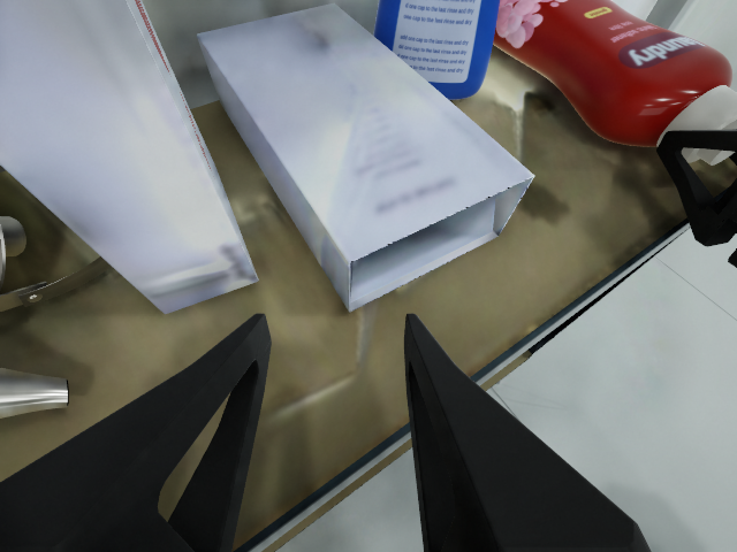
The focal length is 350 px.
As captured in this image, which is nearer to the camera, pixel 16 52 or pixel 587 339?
pixel 16 52

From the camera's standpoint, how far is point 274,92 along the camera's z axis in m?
0.211

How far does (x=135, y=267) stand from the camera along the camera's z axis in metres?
0.156

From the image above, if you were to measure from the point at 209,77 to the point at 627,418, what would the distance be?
906 millimetres

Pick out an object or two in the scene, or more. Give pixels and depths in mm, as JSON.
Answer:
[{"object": "silver teapot", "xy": [20, 392], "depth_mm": 139}, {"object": "red softener bottle", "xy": [621, 87], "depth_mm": 238}]

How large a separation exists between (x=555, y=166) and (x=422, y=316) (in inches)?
6.52

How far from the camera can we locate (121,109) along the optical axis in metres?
0.105

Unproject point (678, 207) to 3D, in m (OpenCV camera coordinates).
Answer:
(0.215, -0.047, 0.244)

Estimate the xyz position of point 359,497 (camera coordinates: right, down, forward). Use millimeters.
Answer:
(-15, 396, 630)

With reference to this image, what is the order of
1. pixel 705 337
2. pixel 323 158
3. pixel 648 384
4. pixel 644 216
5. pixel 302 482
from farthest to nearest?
1. pixel 705 337
2. pixel 648 384
3. pixel 644 216
4. pixel 323 158
5. pixel 302 482

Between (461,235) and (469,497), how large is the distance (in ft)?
0.562

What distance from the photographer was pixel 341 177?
6.94 inches

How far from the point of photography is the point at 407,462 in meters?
0.660

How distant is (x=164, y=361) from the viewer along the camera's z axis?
179 millimetres

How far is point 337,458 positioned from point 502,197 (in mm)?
165

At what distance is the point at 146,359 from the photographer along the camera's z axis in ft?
0.588

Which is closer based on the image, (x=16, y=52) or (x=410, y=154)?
(x=16, y=52)

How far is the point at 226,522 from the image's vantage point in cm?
8.7
